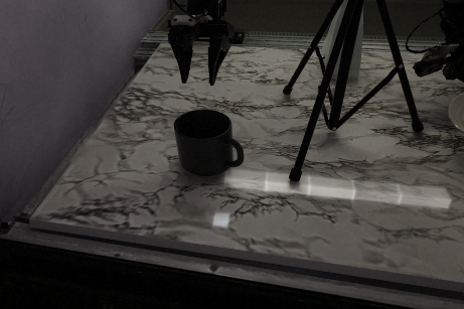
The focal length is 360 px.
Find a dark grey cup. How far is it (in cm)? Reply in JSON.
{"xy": [206, 142], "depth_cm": 57.4}
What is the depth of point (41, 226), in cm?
57.1
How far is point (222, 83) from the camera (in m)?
0.896
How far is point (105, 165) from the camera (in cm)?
66.3
